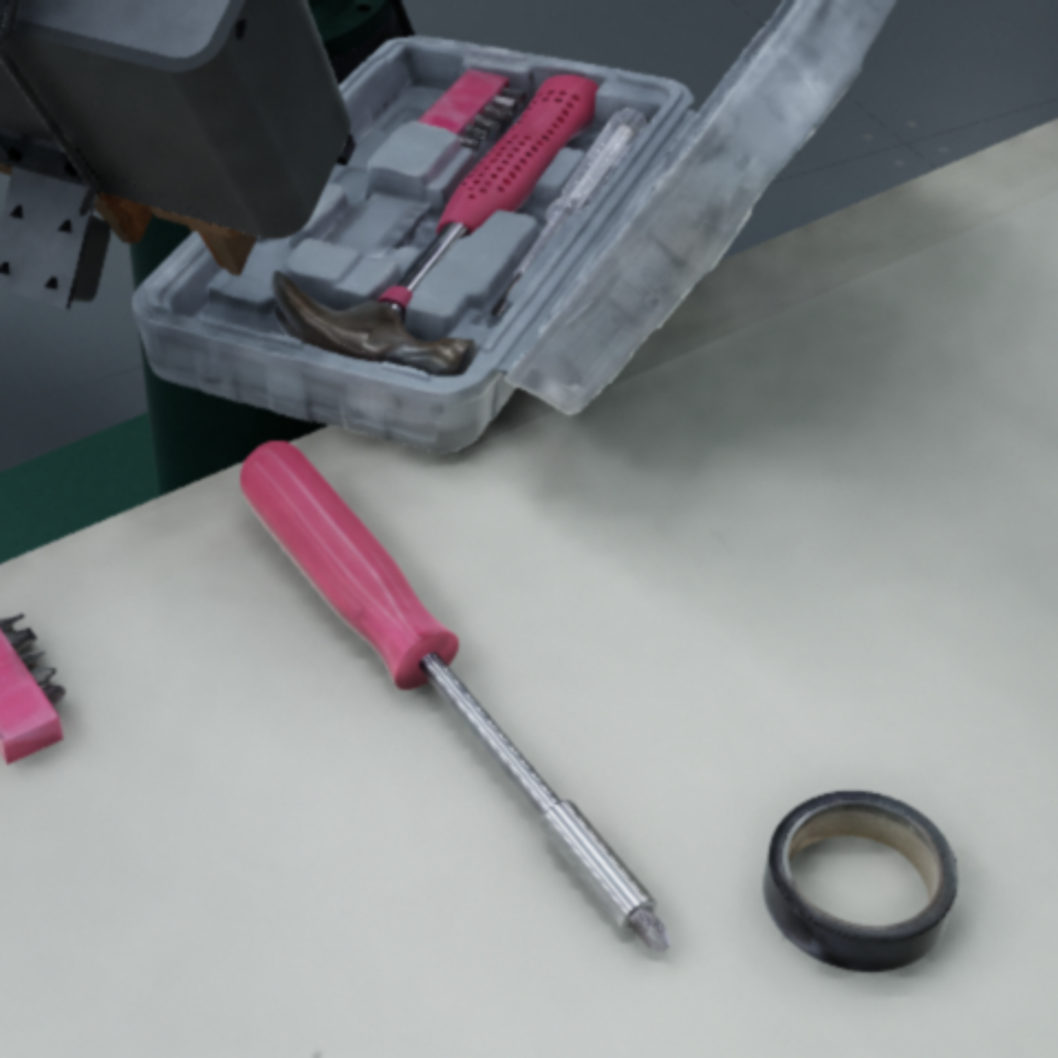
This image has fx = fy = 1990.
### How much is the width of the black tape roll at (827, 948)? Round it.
4 cm

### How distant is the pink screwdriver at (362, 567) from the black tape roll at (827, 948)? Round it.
15 cm

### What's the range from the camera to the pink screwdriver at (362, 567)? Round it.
52 cm

